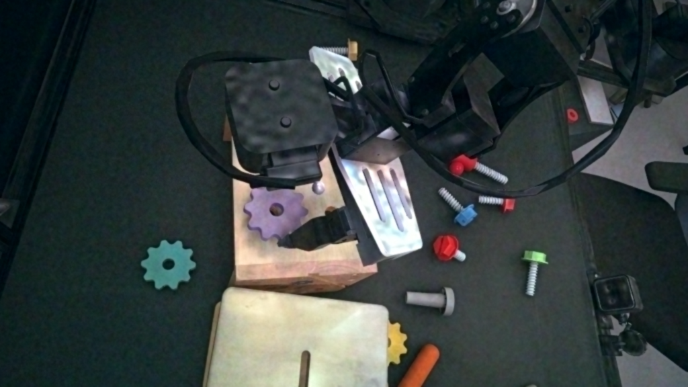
The orange handled screwdriver at (425,354) lies at roughly 0.481 meters from the camera.
From the viewpoint of this photo, the blue headed toy screw at (465,212) is 0.558 meters away.
Of the spot at (39,283) and the spot at (199,38), the lower depth value goes to the spot at (39,283).
The actual distance between the grey bolt at (443,299) and the orange handled screwdriver at (425,354) is close to 0.068 meters.
